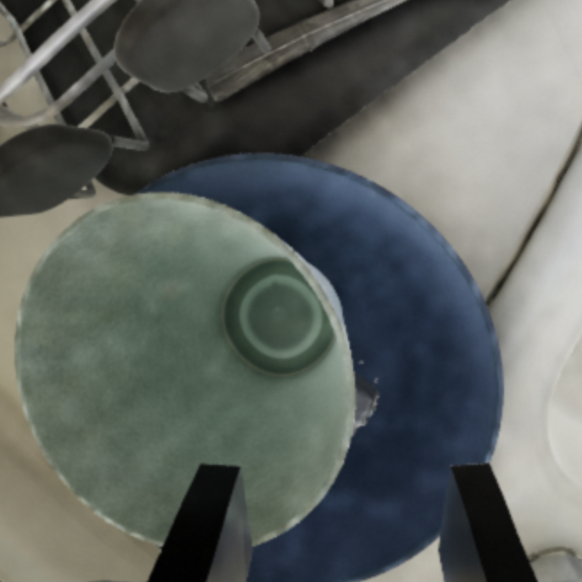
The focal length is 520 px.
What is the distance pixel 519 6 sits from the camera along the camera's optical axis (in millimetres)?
208

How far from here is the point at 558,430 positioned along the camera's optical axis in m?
0.303

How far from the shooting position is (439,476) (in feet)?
0.647

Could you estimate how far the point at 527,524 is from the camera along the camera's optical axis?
0.222 metres

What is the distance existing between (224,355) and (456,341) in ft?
0.331

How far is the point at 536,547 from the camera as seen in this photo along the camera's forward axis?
0.221m

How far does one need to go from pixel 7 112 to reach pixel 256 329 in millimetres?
150

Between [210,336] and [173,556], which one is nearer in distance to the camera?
[173,556]

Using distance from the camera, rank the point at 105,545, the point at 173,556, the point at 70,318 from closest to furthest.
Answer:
1. the point at 173,556
2. the point at 70,318
3. the point at 105,545

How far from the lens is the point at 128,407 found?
0.535 ft

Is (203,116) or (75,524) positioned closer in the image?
(203,116)

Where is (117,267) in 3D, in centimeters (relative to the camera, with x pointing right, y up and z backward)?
(-5.2, 0.6, -15.0)

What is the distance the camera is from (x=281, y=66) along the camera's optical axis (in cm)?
21.5

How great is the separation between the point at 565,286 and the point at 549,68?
0.105 m

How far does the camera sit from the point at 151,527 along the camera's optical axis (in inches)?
4.93

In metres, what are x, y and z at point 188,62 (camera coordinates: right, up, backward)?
(-0.030, 0.064, -0.136)

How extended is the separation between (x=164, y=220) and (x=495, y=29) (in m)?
0.186
